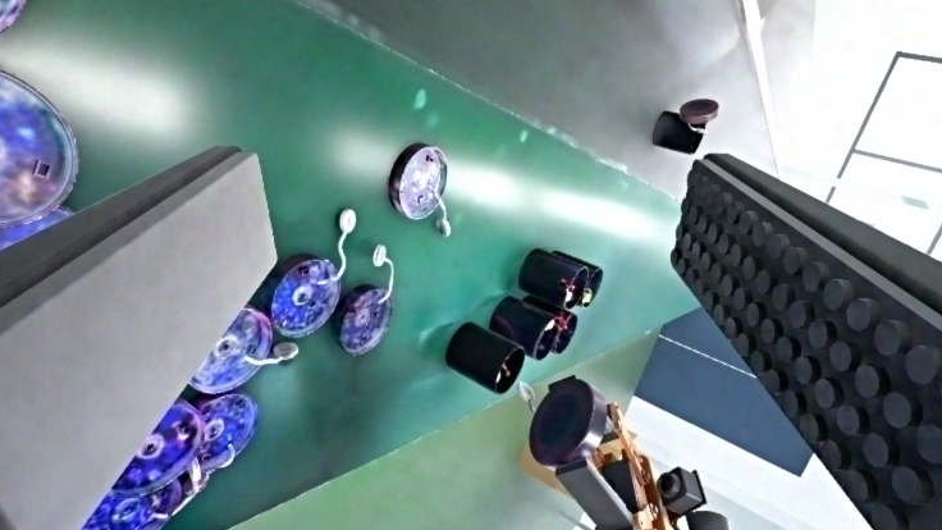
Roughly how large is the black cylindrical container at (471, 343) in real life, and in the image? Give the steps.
True size ~ 9.3 cm
Edge pixels: (450, 340), (518, 374)
Apparent size = sqrt((518 - 450)**2 + (374 - 340)**2) = 76 px
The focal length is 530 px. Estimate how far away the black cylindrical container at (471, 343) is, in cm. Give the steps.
Distance = focal length * true size / apparent size = 530 * 9.3 / 76 = 64.9 cm
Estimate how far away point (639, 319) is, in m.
1.443
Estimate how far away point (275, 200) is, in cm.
34.0
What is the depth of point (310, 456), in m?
0.477
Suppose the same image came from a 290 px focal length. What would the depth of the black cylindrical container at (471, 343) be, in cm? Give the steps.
Distance = focal length * true size / apparent size = 290 * 9.3 / 76 = 35.5 cm
